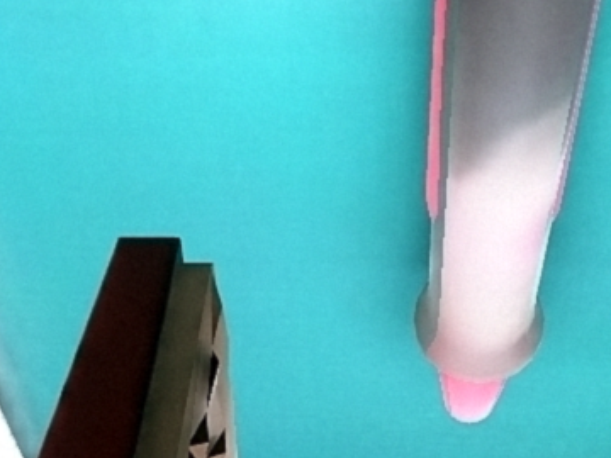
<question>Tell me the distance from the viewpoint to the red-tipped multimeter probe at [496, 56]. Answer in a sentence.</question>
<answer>From the viewpoint of this photo, the red-tipped multimeter probe at [496, 56] is 0.105 m away.</answer>
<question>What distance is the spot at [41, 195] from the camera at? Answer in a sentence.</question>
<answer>The photo places the spot at [41, 195] at a depth of 0.148 m.</answer>
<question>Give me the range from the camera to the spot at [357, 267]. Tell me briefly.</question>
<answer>The depth of the spot at [357, 267] is 0.158 m.</answer>
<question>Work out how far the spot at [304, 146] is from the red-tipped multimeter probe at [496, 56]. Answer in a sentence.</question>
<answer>The straight-line distance between the spot at [304, 146] and the red-tipped multimeter probe at [496, 56] is 0.037 m.</answer>
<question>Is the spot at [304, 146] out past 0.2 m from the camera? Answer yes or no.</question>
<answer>no</answer>
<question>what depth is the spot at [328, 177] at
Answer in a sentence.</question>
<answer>The photo places the spot at [328, 177] at a depth of 0.143 m.</answer>
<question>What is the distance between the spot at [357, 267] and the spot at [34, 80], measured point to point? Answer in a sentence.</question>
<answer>distance from the spot at [357, 267] to the spot at [34, 80] is roughly 0.045 m</answer>
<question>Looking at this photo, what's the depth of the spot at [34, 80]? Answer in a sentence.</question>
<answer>The distance between the lens and the spot at [34, 80] is 0.131 m.</answer>
